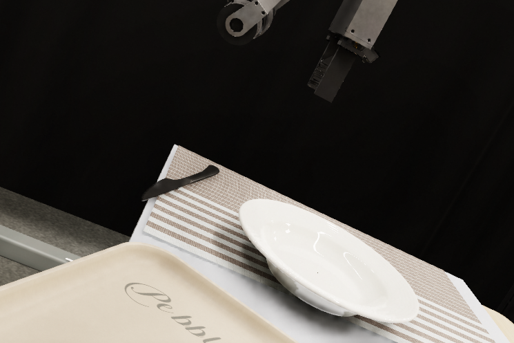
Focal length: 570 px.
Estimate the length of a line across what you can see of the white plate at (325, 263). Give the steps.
Real span ~ 19.5 cm
Opposite edges: (238, 214), (413, 319)
Apparent span = sqrt((413 - 238)**2 + (319 - 214)**2) = 204 px
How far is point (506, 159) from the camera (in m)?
1.78
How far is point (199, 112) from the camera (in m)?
1.63
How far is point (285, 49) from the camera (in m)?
1.62
